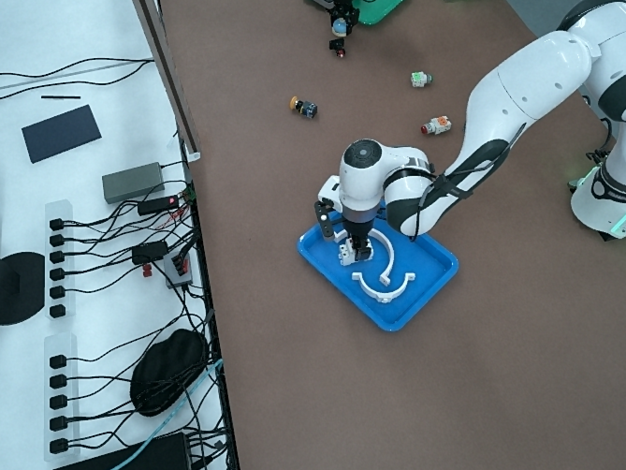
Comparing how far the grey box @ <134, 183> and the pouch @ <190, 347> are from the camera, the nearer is the pouch.
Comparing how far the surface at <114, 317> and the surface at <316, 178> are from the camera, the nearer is the surface at <114, 317>.
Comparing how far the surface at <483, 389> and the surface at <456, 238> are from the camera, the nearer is the surface at <483, 389>.
